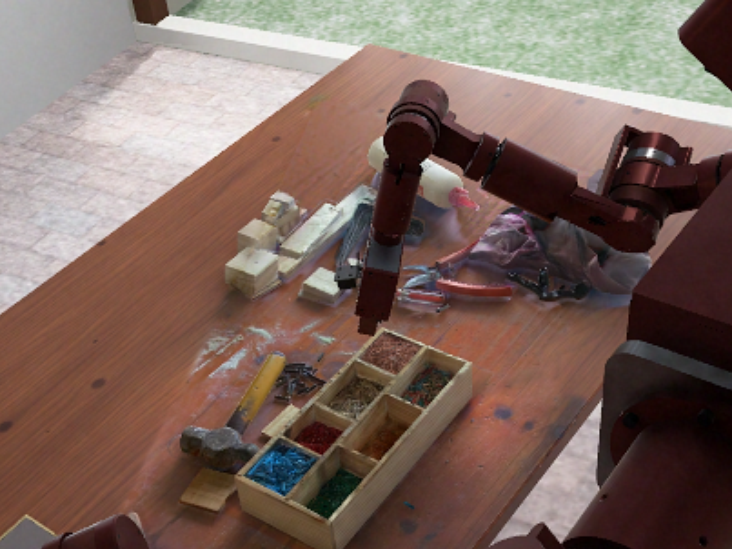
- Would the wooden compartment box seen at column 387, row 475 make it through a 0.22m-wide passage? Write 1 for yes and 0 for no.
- 1
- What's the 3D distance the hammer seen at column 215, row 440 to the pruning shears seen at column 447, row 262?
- 0.5m
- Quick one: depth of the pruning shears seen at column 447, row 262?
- 1.7m
